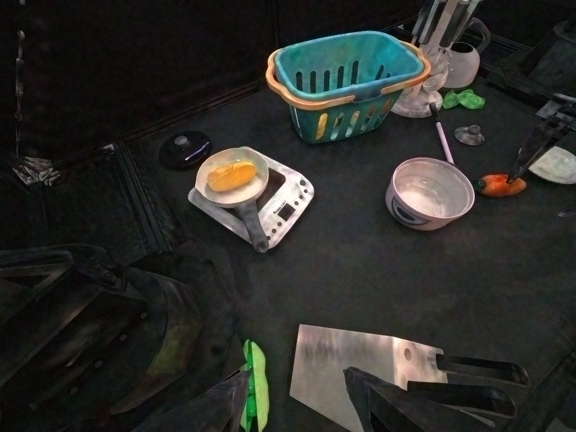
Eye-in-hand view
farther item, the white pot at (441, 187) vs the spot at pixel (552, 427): The spot at pixel (552, 427)
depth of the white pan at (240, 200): 0.356 m
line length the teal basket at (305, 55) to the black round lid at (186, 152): 0.313 m
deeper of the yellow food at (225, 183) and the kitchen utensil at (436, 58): The kitchen utensil
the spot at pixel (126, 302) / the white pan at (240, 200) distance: 0.207 m
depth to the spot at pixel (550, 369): 0.257 m
